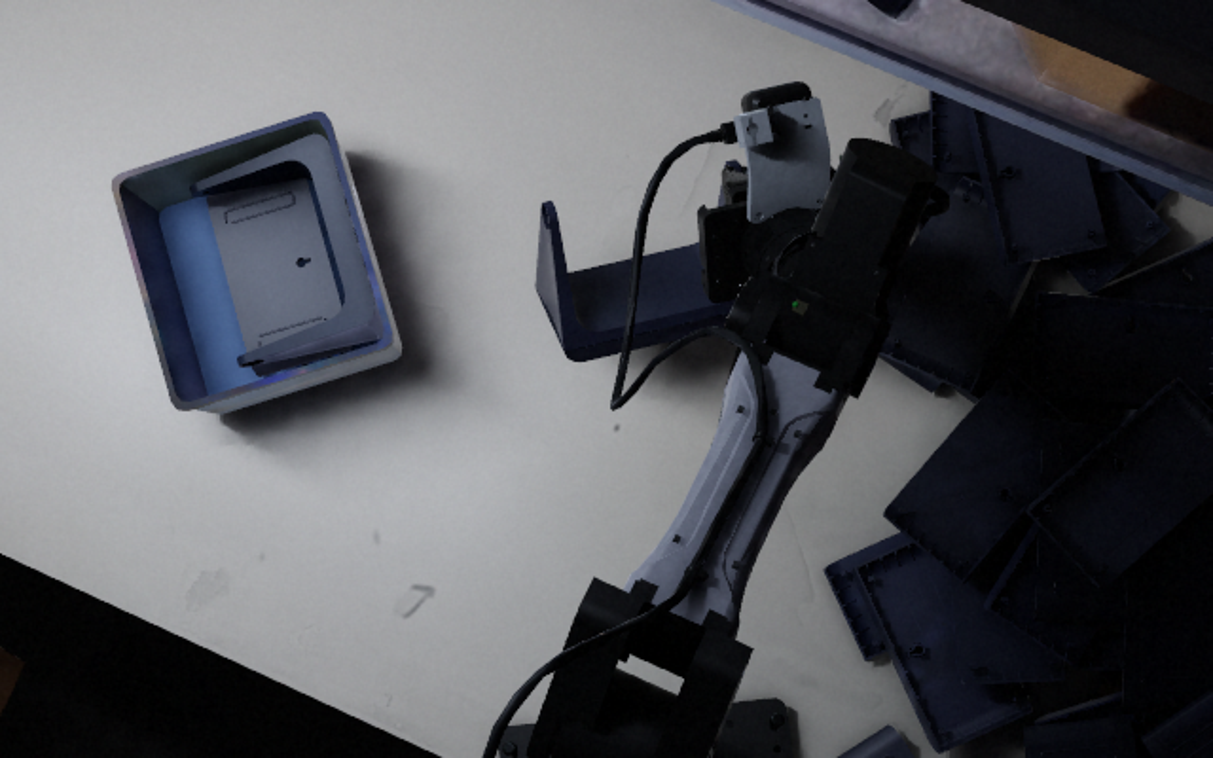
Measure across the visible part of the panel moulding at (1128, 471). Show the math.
Real size: about 7.3 cm
Edge pixels: (1101, 441), (1176, 526)
Apparent size = sqrt((1176 - 1101)^2 + (526 - 441)^2) = 113 px
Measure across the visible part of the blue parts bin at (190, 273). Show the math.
Real size: about 17.8 cm
Edge pixels: (218, 142), (291, 392)
Apparent size = sqrt((291 - 218)^2 + (392 - 142)^2) = 260 px
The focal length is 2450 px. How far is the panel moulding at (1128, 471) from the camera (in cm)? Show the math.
Depth = focal length * real size / apparent size = 2450 * 7.3 / 113 = 158.3 cm
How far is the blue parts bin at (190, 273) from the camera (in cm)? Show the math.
Depth = focal length * real size / apparent size = 2450 * 17.8 / 260 = 167.7 cm
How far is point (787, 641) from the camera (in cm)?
169.3
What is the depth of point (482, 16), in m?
1.766
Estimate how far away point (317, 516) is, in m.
1.726
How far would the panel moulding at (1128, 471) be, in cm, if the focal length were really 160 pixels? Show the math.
Depth = focal length * real size / apparent size = 160 * 7.3 / 113 = 10.3 cm
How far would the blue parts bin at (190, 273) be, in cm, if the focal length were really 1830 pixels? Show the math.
Depth = focal length * real size / apparent size = 1830 * 17.8 / 260 = 125.3 cm
